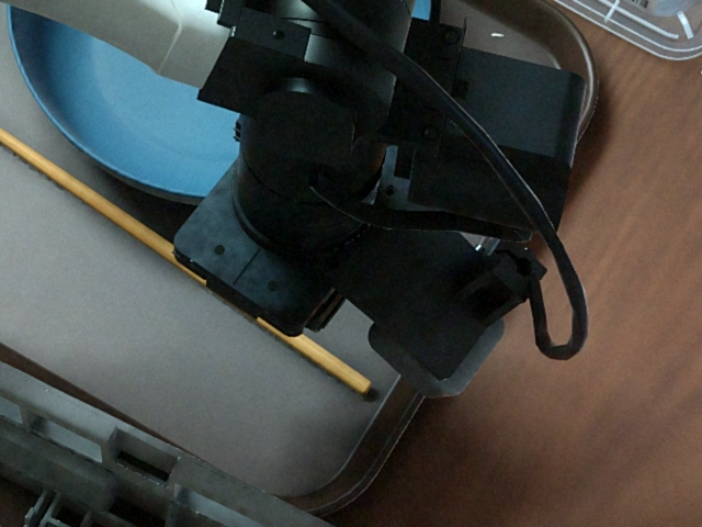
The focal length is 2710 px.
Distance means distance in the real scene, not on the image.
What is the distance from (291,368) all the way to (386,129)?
0.28m

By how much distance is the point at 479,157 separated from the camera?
3.312ft

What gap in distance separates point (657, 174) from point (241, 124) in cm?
33.0

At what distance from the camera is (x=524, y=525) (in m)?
1.24

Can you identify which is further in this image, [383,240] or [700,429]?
[700,429]

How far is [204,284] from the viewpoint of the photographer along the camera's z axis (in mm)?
1258

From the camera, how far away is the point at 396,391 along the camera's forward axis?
1.25 m

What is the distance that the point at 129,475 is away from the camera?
3.799 feet

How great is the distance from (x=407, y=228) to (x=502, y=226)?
3.7 centimetres

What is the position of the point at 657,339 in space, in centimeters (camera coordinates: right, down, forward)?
(14.5, 3.6, 127.8)

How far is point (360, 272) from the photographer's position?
3.596 feet

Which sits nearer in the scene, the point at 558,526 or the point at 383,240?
the point at 383,240

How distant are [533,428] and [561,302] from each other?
6.5 centimetres

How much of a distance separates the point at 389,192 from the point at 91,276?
202 mm

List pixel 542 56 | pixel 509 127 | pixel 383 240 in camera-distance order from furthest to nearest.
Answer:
pixel 542 56
pixel 383 240
pixel 509 127

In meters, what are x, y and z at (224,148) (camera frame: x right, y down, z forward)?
(-0.060, -0.055, 1.288)

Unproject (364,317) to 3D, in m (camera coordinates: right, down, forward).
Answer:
(0.006, 0.025, 1.264)

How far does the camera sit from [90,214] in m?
1.27

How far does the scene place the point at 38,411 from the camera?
113.5cm

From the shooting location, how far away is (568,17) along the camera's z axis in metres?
1.34

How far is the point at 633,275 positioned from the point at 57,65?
29.2 centimetres

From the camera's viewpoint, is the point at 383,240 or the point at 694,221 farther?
the point at 694,221

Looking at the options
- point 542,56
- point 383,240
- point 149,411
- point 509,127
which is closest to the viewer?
point 509,127
